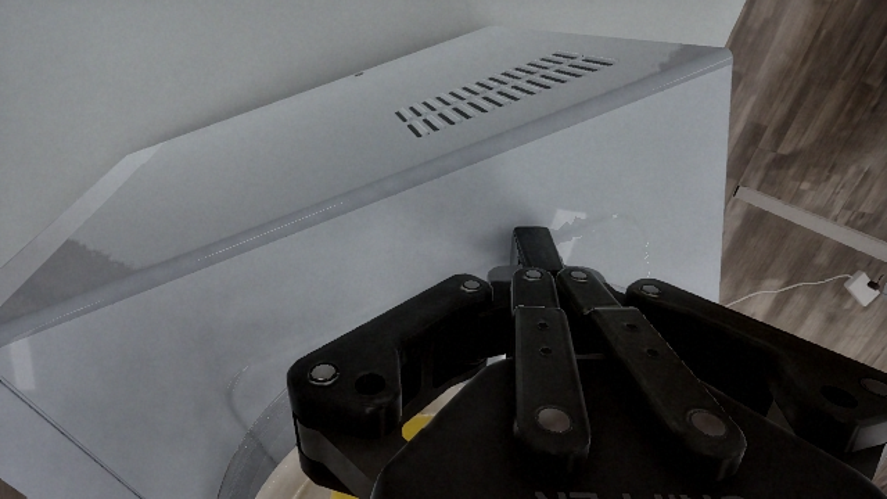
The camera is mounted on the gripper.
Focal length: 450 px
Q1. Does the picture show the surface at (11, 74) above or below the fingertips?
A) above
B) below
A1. A

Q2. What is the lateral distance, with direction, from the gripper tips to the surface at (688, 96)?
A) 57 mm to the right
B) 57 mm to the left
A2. A

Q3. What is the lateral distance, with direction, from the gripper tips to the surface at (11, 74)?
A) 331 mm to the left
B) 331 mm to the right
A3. A

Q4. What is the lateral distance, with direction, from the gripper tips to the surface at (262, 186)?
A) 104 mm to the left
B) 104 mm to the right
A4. A

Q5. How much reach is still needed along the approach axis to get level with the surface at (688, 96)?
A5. 18 mm

